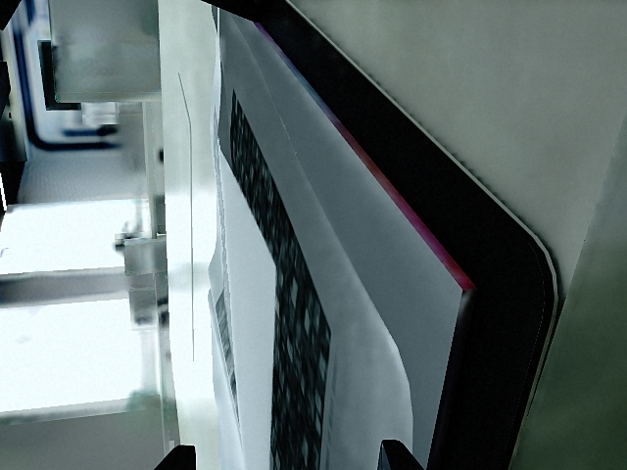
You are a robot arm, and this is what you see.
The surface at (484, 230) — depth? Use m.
0.104 m
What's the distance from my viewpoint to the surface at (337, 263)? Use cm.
14.9 cm
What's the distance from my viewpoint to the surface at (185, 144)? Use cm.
70.6 cm
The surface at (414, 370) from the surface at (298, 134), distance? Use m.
0.099 m
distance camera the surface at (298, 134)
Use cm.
20.7 cm
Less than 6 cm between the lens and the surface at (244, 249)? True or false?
false
